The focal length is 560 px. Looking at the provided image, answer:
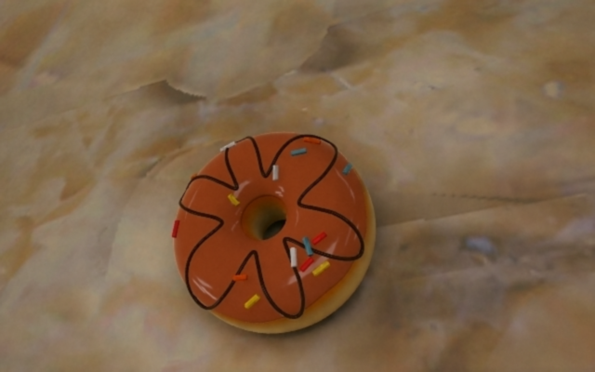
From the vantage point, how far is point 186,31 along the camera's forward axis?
216mm

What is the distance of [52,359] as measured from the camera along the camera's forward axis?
0.17 m

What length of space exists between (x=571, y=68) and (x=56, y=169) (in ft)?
0.57

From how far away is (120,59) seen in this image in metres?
0.22

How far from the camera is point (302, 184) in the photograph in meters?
0.14

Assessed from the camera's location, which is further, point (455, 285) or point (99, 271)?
point (99, 271)

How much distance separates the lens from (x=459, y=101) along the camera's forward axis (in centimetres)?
16.8

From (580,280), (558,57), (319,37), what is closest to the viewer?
(580,280)

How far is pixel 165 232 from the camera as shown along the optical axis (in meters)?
0.18

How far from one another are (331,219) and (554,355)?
0.06 metres

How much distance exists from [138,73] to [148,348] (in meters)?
0.10

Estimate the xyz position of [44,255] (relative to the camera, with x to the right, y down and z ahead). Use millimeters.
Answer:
(-85, 23, 188)

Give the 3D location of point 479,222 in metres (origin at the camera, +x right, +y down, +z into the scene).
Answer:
(0.049, 0.010, 0.150)

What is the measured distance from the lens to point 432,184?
15.9 cm

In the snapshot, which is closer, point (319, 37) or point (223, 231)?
point (223, 231)

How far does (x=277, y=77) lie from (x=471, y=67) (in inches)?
2.51

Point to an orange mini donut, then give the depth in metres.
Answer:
[276,173], 0.147 metres

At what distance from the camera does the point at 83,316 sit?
17.3 cm
